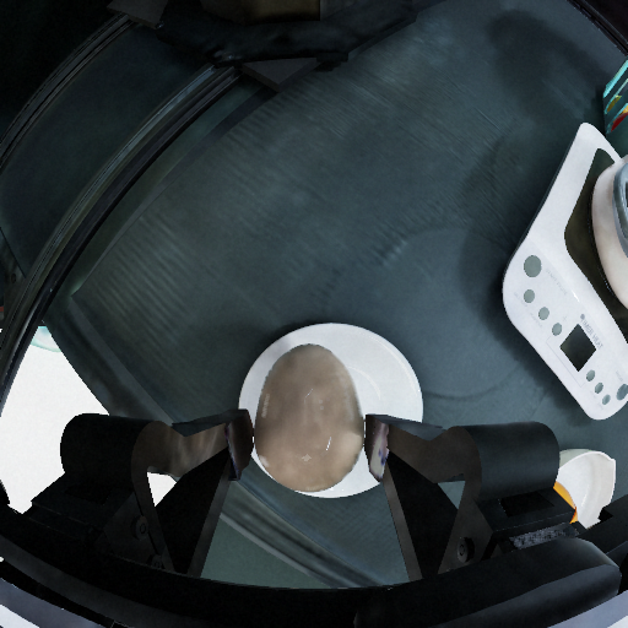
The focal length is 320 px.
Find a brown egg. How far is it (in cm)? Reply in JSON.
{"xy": [301, 412], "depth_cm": 10.2}
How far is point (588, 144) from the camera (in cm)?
14.2
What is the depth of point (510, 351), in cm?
17.3
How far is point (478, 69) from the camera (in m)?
0.178
